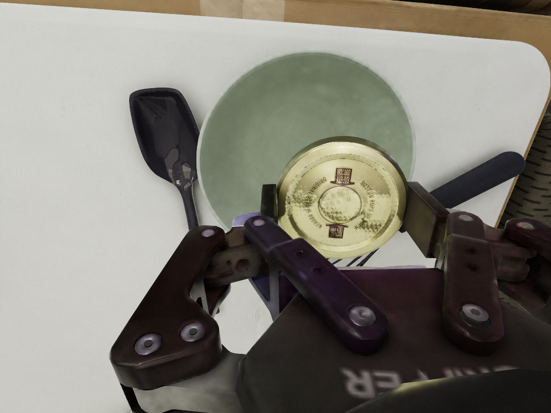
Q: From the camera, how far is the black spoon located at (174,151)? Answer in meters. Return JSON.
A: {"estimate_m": 0.276}
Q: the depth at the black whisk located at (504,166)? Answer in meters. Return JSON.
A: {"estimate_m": 0.273}
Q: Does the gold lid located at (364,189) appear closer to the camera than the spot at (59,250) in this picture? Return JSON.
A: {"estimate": true}
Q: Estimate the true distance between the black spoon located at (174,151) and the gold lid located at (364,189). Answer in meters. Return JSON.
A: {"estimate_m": 0.185}
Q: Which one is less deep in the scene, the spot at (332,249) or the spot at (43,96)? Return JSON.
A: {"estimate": "spot at (332,249)"}
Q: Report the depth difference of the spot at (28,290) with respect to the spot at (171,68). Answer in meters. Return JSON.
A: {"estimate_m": 0.092}
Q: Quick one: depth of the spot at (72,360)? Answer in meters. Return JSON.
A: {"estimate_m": 0.392}
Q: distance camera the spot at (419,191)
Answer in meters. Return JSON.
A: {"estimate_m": 0.146}
